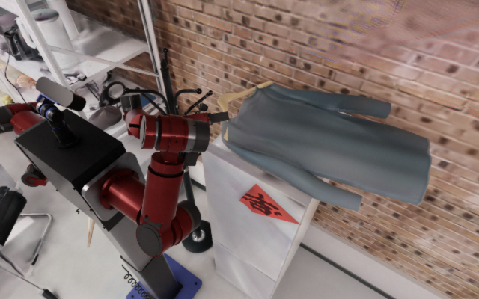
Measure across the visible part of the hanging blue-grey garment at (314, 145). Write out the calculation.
Physical size ≈ 77.4 cm
Edges: (220, 130), (430, 165)
Size in pixels = √((430 - 220)² + (165 - 130)²) = 213 px
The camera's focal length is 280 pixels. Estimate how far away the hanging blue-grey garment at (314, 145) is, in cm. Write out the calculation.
Distance = focal length · physical size / size in pixels = 280 · 77.4 / 213 = 101.7 cm
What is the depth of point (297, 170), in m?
0.973
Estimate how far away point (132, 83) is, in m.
2.138
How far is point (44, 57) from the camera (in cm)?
123.9
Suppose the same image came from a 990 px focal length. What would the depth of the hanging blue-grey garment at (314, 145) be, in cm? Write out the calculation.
Distance = focal length · physical size / size in pixels = 990 · 77.4 / 213 = 359.7 cm
